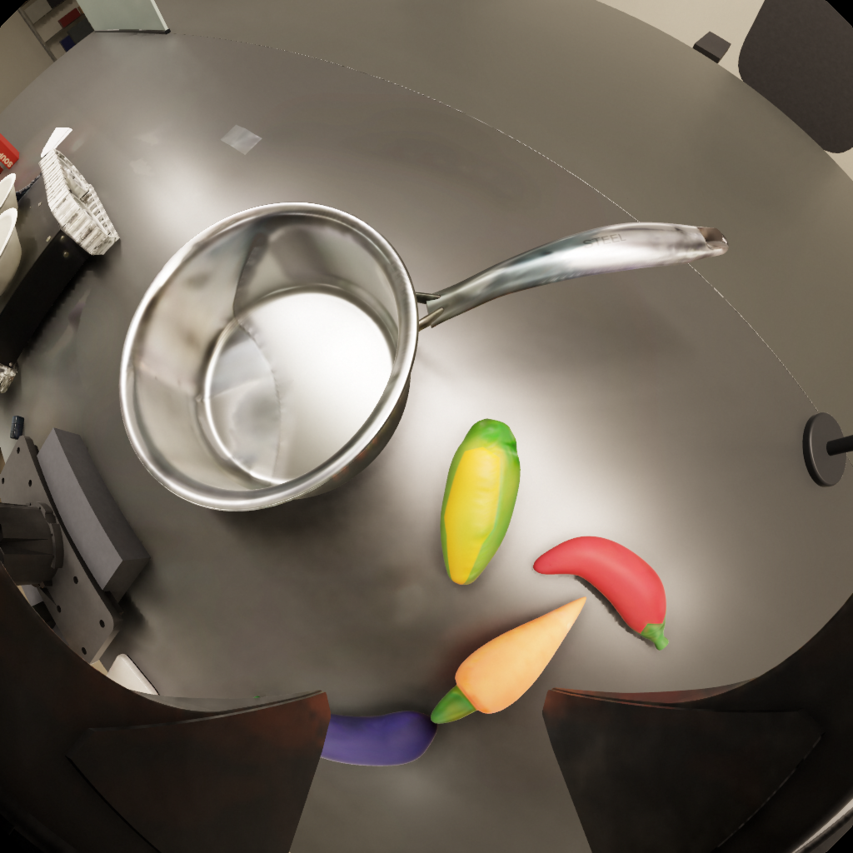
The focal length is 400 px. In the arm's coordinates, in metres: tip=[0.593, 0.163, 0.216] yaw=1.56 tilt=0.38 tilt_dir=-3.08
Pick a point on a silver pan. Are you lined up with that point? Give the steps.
Silver pan: pixel (271, 417)
Spot straight below the gripper: (438, 599)
Offset right in the picture ≈ -0.114 m
Offset up in the picture ≈ 0.119 m
Picture right, in the arm's axes = (cos(yaw), sin(yaw)) = (cos(1.56), sin(1.56)) = (0.011, 1.000)
Picture up, in the arm's axes = (-sin(yaw), cos(yaw)) = (-1.000, 0.011)
Move = offset right × picture right + offset up × picture up = -0.114 × (0.011, 1.000) + 0.119 × (-1.000, 0.011) = (-0.120, -0.113) m
New position = tip + move = (0.593, 0.163) + (-0.120, -0.113) = (0.473, 0.050) m
Distance to move = √((-0.120)² + (-0.113)²) = 0.165 m
Lined up (within 0.02 m)? 0.165 ≥ 0.02, so no
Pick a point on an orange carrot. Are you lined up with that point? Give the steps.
Orange carrot: pixel (520, 657)
Spot straight below the gripper: (438, 599)
Offset right in the picture ≈ 0.047 m
Offset up in the picture ≈ -0.029 m
Picture right, in the arm's axes = (cos(yaw), sin(yaw)) = (cos(1.56), sin(1.56)) = (0.011, 1.000)
Picture up, in the arm's axes = (-sin(yaw), cos(yaw)) = (-1.000, 0.011)
Move = offset right × picture right + offset up × picture up = 0.047 × (0.011, 1.000) + (-0.029) × (-1.000, 0.011) = (0.030, 0.047) m
New position = tip + move = (0.593, 0.163) + (0.030, 0.047) = (0.623, 0.210) m
Distance to move = √(0.030² + 0.047²) = 0.056 m
Lined up (within 0.02 m)? 0.056 ≥ 0.02, so no
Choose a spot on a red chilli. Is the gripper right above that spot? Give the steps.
Red chilli: pixel (641, 605)
Spot straight below the gripper: (438, 599)
Offset right in the picture ≈ 0.125 m
Offset up in the picture ≈ -0.007 m
Picture right, in the arm's axes = (cos(yaw), sin(yaw)) = (cos(1.56), sin(1.56)) = (0.011, 1.000)
Picture up, in the arm's axes = (-sin(yaw), cos(yaw)) = (-1.000, 0.011)
Move = offset right × picture right + offset up × picture up = 0.125 × (0.011, 1.000) + (-0.007) × (-1.000, 0.011) = (0.008, 0.125) m
New position = tip + move = (0.593, 0.163) + (0.008, 0.125) = (0.601, 0.288) m
Distance to move = √(0.008² + 0.125²) = 0.125 m
Lined up (within 0.02 m)? 0.125 ≥ 0.02, so no
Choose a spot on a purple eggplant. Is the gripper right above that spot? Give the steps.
Purple eggplant: pixel (401, 739)
Spot straight below the gripper: (438, 599)
Offset right in the picture ≈ -0.021 m
Offset up in the picture ≈ -0.086 m
Picture right, in the arm's axes = (cos(yaw), sin(yaw)) = (cos(1.56), sin(1.56)) = (0.011, 1.000)
Picture up, in the arm's axes = (-sin(yaw), cos(yaw)) = (-1.000, 0.011)
Move = offset right × picture right + offset up × picture up = -0.021 × (0.011, 1.000) + (-0.086) × (-1.000, 0.011) = (0.086, -0.022) m
New position = tip + move = (0.593, 0.163) + (0.086, -0.022) = (0.679, 0.141) m
Distance to move = √(0.086² + (-0.022)²) = 0.089 m
Lined up (within 0.02 m)? 0.089 ≥ 0.02, so no
